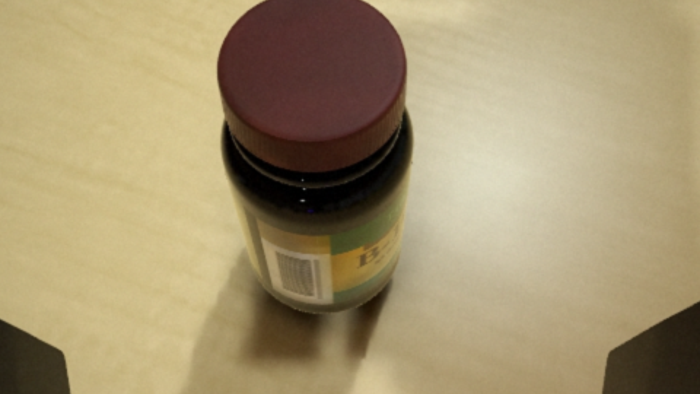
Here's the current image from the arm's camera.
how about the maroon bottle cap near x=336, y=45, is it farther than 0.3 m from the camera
No
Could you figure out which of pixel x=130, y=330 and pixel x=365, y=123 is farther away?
Pixel x=130, y=330
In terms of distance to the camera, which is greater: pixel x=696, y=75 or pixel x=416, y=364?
Pixel x=696, y=75
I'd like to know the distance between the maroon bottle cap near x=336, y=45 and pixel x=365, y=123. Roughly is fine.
Around 0.02 m
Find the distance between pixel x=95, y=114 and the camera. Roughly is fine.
Around 0.28 m
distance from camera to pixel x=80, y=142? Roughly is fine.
Around 0.27 m
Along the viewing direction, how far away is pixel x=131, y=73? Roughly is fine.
Around 0.28 m
